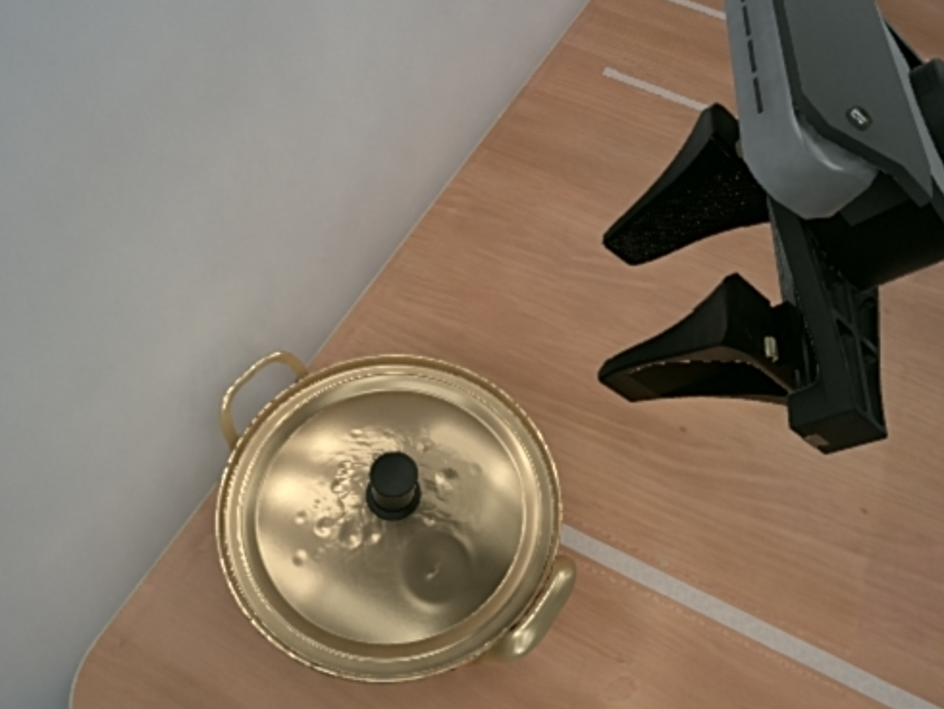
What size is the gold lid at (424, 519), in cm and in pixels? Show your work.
Real size ≈ 17.0 cm
Edges: (216, 519), (562, 519)
Size in the image = 562 - 216 = 346 px
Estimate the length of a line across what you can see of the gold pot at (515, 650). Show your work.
Real size ≈ 5.7 cm
Edges: (493, 664), (575, 566)
Size in the image = √((575 - 493)² + (664 - 566)²) = 128 px
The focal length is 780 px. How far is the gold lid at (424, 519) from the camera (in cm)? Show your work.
Distance from the camera = focal length · real size / size in the image = 780 · 17.0 / 346 = 38.3 cm
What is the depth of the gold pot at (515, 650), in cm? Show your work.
Distance from the camera = focal length · real size / size in the image = 780 · 5.7 / 128 = 34.7 cm
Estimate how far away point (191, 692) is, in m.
0.389
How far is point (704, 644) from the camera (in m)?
0.428
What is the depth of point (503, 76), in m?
0.659
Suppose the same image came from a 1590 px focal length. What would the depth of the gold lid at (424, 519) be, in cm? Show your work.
Distance from the camera = focal length · real size / size in the image = 1590 · 17.0 / 346 = 78.1 cm
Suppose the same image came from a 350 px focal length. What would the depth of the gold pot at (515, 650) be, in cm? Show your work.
Distance from the camera = focal length · real size / size in the image = 350 · 5.7 / 128 = 15.6 cm
